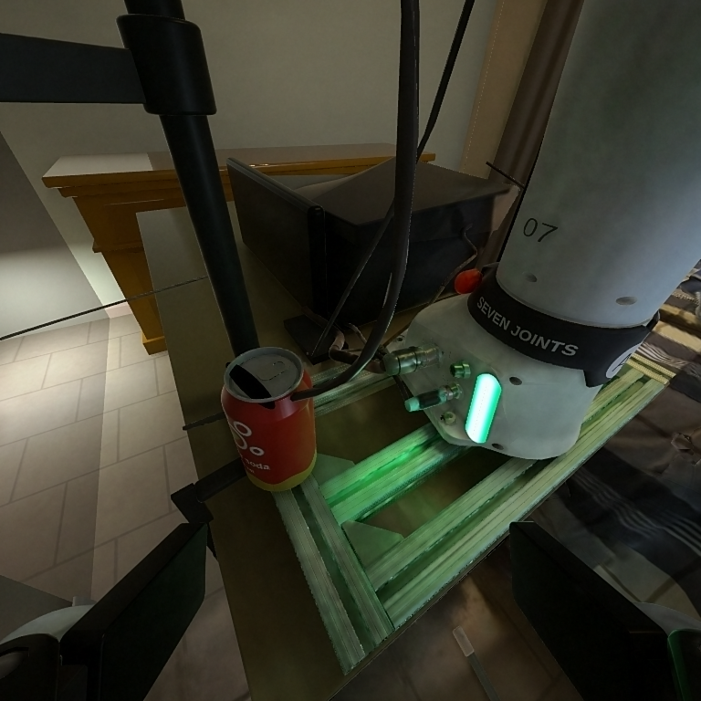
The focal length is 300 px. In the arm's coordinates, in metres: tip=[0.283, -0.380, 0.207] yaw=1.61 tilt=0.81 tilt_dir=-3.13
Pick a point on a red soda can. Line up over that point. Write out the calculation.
Red soda can: pixel (268, 387)
Spot straight below the gripper: (347, 619)
Error right in the picture ≈ -0.055 m
Error up in the picture ≈ 0.100 m
Picture right, in the arm's axes = (cos(yaw), sin(yaw)) = (cos(1.61), sin(1.61)) = (-0.039, 0.999)
Picture up, in the arm's axes = (-sin(yaw), cos(yaw)) = (-0.999, -0.039)
Move = error right × picture right + error up × picture up = -0.055 × (-0.039, 0.999) + 0.100 × (-0.999, -0.039) = (-0.098, -0.059) m
Goal = tip + move = (0.283, -0.380) + (-0.098, -0.059) = (0.185, -0.439) m
Distance to move = √((-0.098)² + (-0.059)²) = 0.114 m
Lined up before the move (within 0.02 m)? 0.114 ≥ 0.02, so no
